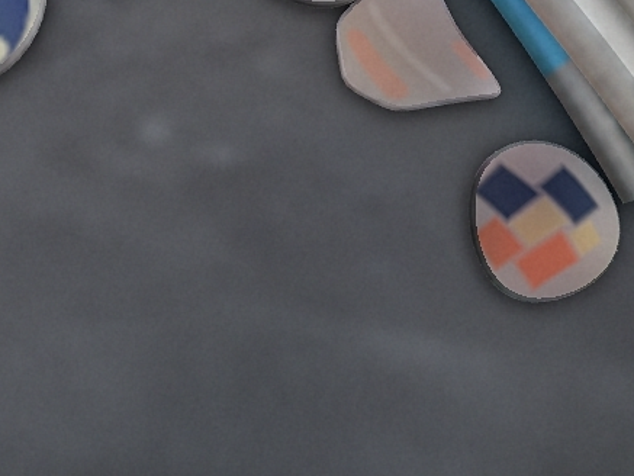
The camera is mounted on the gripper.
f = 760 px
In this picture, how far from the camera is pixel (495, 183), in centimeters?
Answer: 30.5 cm
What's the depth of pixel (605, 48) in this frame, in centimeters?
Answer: 26.7 cm
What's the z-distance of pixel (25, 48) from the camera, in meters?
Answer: 0.284 m
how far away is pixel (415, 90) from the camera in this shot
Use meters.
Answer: 0.305 m
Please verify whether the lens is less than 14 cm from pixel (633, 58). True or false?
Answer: false
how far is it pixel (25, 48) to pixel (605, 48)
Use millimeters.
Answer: 227 mm
